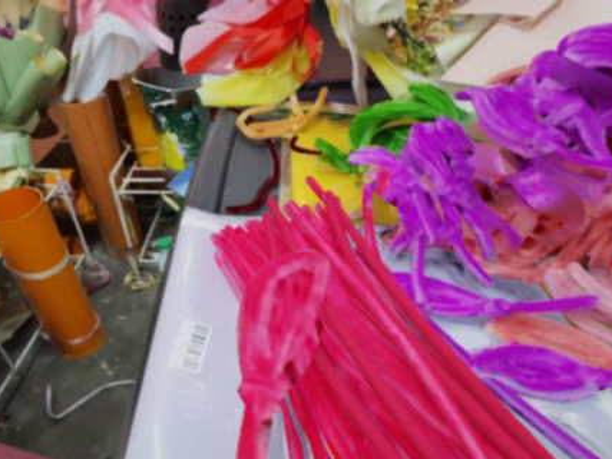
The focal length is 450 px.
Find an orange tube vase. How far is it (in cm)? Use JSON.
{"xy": [29, 253], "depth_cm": 75.6}
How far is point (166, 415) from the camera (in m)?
0.23
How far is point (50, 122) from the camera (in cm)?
122.5
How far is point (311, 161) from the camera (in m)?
0.49
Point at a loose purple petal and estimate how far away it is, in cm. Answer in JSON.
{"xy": [533, 362], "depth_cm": 25.7}
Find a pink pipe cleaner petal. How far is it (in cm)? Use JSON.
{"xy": [274, 314], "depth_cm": 17.4}
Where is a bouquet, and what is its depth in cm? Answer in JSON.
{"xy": [245, 59], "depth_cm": 64.8}
